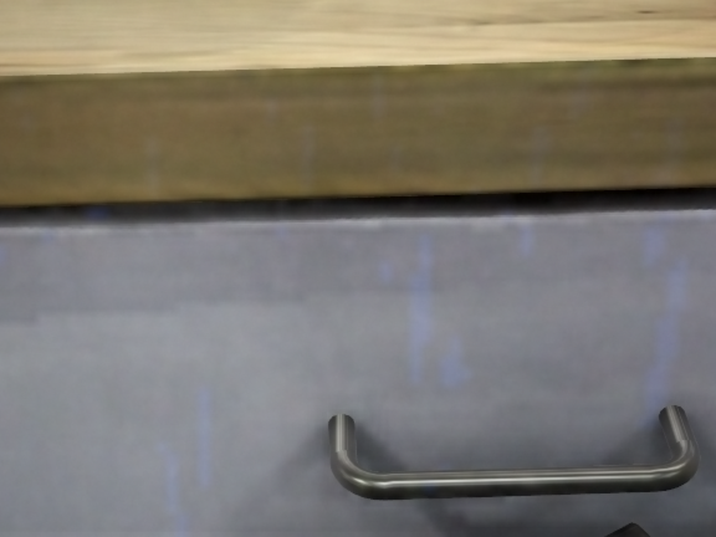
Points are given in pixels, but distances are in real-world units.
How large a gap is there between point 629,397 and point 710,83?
107mm

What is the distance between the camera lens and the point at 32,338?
379 mm

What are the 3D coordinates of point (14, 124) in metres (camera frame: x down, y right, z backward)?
(-0.037, -0.088, -0.335)

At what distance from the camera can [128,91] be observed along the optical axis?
1.087 feet

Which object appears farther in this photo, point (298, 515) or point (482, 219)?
point (298, 515)

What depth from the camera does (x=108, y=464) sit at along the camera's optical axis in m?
0.406

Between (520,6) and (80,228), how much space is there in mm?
135

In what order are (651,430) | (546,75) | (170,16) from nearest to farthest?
(546,75) → (170,16) → (651,430)

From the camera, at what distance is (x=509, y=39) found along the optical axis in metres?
0.342

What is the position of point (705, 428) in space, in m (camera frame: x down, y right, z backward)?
(0.049, 0.107, -0.407)

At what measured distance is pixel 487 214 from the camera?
0.364 meters

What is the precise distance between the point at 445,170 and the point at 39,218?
0.113 metres

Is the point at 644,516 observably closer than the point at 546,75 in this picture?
No

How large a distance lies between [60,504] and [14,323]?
0.230ft

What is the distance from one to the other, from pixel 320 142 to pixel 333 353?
0.073 metres

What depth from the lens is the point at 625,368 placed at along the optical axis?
1.290 feet

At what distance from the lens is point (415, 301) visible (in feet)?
1.236

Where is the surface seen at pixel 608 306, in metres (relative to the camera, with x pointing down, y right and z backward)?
(0.011, 0.072, -0.381)

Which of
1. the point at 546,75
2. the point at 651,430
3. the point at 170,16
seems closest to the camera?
the point at 546,75

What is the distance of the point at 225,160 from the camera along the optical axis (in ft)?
1.126

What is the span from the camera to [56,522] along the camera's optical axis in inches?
16.48

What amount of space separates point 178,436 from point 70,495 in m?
0.042

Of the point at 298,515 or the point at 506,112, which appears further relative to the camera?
the point at 298,515
